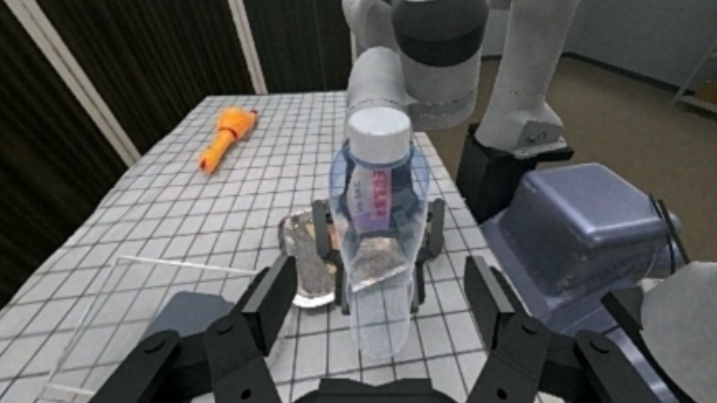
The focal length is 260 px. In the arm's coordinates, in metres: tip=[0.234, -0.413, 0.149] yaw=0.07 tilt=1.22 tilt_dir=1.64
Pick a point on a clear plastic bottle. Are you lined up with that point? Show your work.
Clear plastic bottle: at (379, 276)
Spot straight below the gripper: (380, 390)
Offset right in the picture: about -0.002 m
Offset up in the picture: about 0.007 m
Picture right, in the arm's axes = (cos(yaw), sin(yaw)) = (cos(0.07), sin(0.07)) = (0.998, 0.070)
Picture up, in the arm's axes = (-sin(yaw), cos(yaw)) = (-0.070, 0.998)
Move = offset right * picture right + offset up * picture up = -0.002 * (0.998, 0.070) + 0.007 * (-0.070, 0.998) = (-0.002, 0.007) m
New position = tip + move = (0.234, -0.413) + (-0.002, 0.007) = (0.232, -0.406) m
Length of the move = sqrt((-0.002)^2 + 0.007^2) = 0.007 m
Lined up (within 0.02 m)? 0.007 < 0.02, so yes
